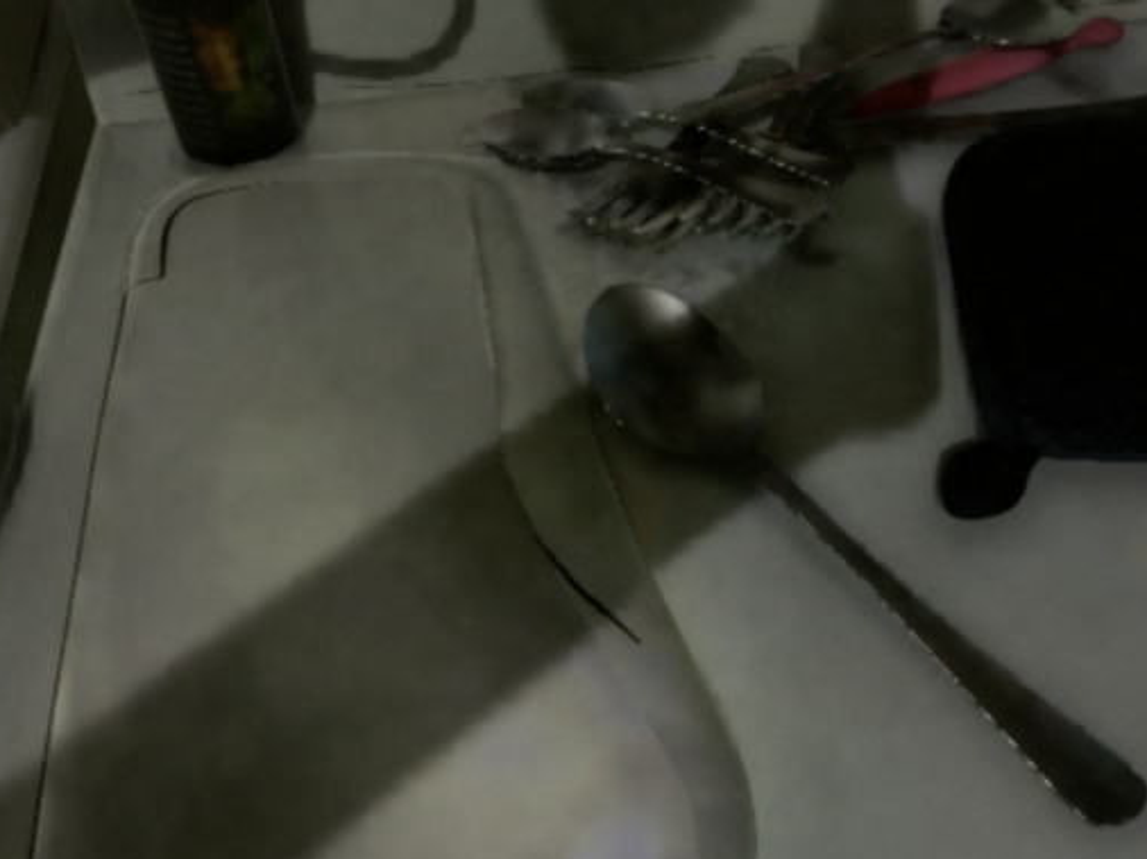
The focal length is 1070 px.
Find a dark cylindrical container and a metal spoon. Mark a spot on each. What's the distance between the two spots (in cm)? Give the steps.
Dark cylindrical container: pixel (250, 109), depth ≈ 35.5 cm
Metal spoon: pixel (665, 375), depth ≈ 28.8 cm
Difference in the image plane ≈ 17.1 cm
Depth difference = 35.5 - 28.8 = 6.7 cm
Distance = √(difference in the image plane² + depth difference²) = √(17.1² + 6.7²) = 18.4 cm
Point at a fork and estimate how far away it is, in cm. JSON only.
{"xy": [667, 182], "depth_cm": 34.7}
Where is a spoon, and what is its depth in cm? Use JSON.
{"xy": [554, 139], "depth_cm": 37.3}
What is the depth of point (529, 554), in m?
0.24
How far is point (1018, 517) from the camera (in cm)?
26.5
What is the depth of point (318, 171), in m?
0.36
